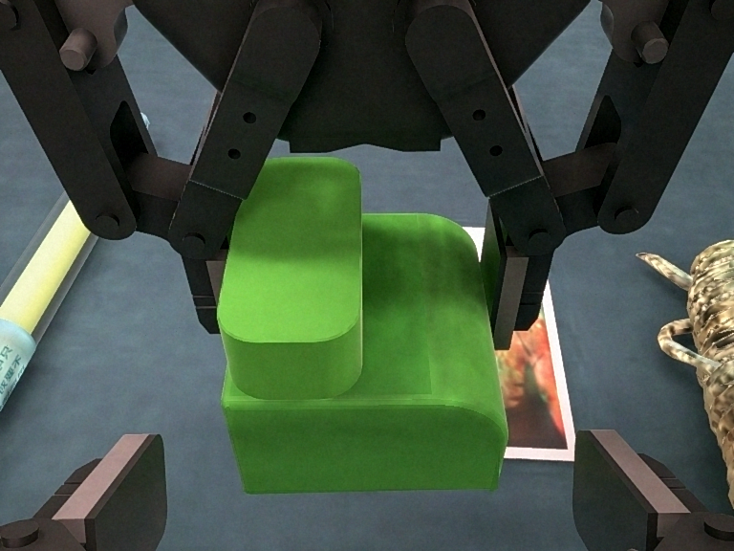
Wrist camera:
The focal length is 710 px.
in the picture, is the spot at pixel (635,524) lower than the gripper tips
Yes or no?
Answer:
yes
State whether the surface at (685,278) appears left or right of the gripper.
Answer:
right
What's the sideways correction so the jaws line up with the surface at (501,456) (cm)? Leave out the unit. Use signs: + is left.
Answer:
-3.0
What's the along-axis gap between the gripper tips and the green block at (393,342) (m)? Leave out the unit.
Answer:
0.009
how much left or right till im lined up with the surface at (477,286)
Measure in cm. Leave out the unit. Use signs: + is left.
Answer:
-2.8
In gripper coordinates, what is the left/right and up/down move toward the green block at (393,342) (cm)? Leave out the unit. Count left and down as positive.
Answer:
-0.5, -2.4
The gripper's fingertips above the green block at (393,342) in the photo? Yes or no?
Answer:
no
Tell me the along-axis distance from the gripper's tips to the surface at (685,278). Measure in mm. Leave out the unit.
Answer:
187
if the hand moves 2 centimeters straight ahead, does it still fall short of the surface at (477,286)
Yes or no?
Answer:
yes
